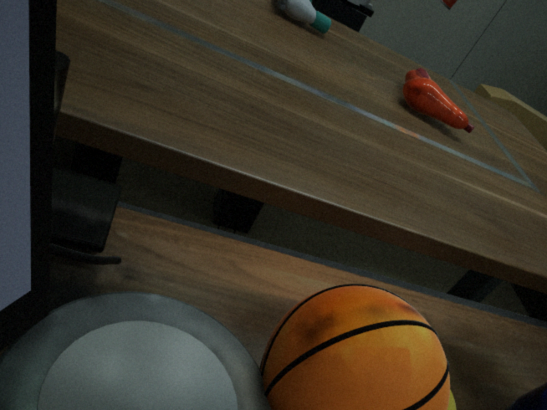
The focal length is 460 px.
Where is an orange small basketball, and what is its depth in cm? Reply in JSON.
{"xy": [363, 378], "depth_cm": 24.0}
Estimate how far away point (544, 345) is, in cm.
56.2
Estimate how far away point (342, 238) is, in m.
2.056
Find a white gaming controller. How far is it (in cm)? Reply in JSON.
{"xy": [298, 9], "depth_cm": 84.2}
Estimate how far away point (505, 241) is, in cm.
59.1
